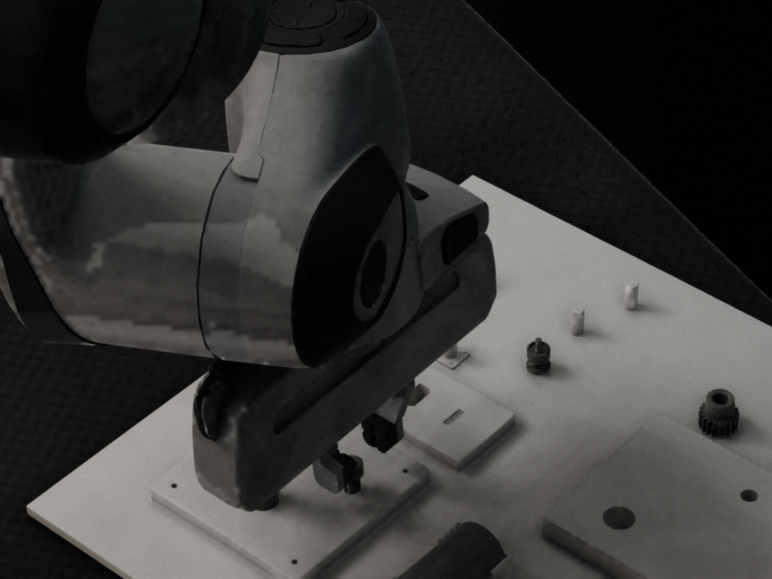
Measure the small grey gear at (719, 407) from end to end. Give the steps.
Physical size ≈ 2.8 cm
Endpoints: (717, 438), (721, 389)
Apparent size = √((721 - 717)² + (438 - 389)²) = 49 px
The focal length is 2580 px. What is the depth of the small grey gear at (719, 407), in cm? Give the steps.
Depth = focal length × physical size / apparent size = 2580 × 2.8 / 49 = 147.4 cm
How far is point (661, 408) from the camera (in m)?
1.464
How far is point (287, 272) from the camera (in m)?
1.144
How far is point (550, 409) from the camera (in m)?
1.466
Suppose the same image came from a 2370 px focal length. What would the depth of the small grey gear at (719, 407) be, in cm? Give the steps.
Depth = focal length × physical size / apparent size = 2370 × 2.8 / 49 = 135.4 cm
